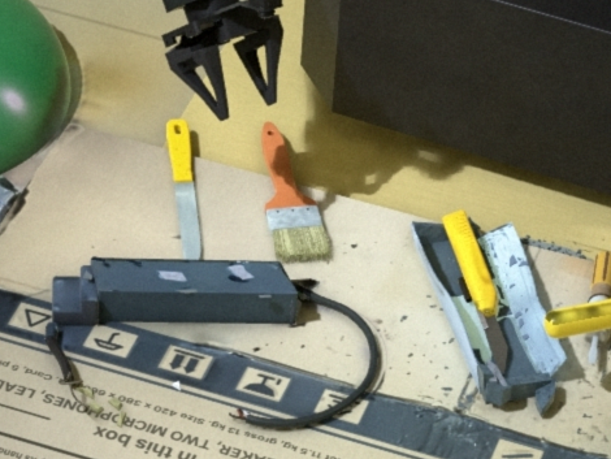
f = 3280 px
In this image, the depth of the spot at pixel 304,103 is roughly 3.6 m.
Measured from the camera, the spot at pixel 521,121 is 3.4 m away.
The scene depth at the spot at pixel 575,373 is 3.3 m.
Seen from the camera, the spot at pixel 519,35 lies at a depth of 3.4 m.
The distance from the camera to the dark rectangular electrical box seen at 178,288 comes out to 3.3 m.
